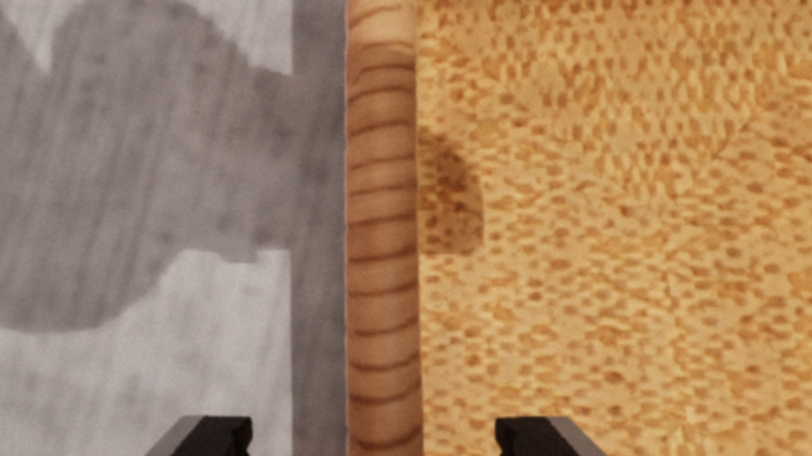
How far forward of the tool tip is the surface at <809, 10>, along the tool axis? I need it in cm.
9.2 cm
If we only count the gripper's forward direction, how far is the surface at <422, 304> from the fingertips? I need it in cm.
9.5 cm
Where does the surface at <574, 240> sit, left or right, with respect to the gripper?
right
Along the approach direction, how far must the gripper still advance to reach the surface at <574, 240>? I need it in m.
0.093 m
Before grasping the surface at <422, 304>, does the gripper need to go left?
no
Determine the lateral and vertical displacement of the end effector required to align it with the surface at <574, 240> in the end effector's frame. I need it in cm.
right by 9.9 cm, up by 3.9 cm
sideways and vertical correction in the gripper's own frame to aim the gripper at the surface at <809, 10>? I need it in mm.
right by 221 mm, up by 154 mm
